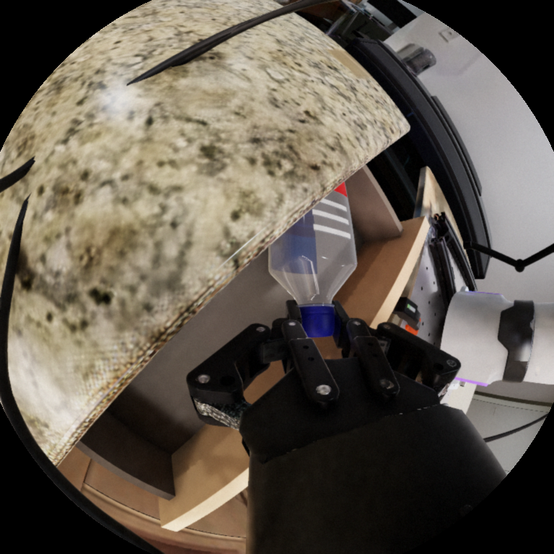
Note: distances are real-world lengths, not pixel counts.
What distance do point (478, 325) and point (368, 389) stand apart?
25.8 cm

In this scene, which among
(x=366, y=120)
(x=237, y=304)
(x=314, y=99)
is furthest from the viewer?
(x=237, y=304)

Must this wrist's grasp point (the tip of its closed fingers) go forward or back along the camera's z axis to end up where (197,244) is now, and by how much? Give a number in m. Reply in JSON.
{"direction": "back", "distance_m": 0.099}

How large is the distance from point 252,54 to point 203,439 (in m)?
0.336

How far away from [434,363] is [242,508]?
0.501m

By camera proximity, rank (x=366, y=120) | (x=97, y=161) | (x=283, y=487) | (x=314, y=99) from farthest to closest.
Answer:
(x=366, y=120) → (x=314, y=99) → (x=97, y=161) → (x=283, y=487)

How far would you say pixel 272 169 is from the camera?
0.276 ft

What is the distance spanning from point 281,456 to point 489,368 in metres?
0.311

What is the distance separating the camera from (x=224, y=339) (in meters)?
0.200

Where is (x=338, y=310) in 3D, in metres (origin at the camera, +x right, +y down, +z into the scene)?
(0.045, 0.024, 0.146)

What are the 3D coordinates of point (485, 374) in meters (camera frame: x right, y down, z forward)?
(0.278, 0.129, 0.156)

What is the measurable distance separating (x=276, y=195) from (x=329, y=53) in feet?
0.664

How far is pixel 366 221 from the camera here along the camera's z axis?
26.4 cm

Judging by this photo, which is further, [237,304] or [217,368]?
[237,304]

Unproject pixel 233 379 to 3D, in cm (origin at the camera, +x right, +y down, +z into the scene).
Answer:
(-1.8, 4.1, 7.7)

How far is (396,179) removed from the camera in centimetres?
82.0

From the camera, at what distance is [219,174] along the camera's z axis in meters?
0.074

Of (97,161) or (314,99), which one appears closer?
(97,161)

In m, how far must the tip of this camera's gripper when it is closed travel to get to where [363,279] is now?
0.096

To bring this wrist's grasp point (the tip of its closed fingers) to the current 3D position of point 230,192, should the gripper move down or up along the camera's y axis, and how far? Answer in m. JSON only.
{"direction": "up", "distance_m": 0.061}

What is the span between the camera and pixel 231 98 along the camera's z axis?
0.076 m

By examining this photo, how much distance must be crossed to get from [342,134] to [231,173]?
83mm

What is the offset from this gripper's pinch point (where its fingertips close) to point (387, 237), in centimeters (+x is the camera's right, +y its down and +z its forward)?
(12.7, -8.3, 9.4)

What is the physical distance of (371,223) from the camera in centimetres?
26.1

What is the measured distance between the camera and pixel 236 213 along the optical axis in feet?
0.252

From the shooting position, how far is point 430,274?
0.284m
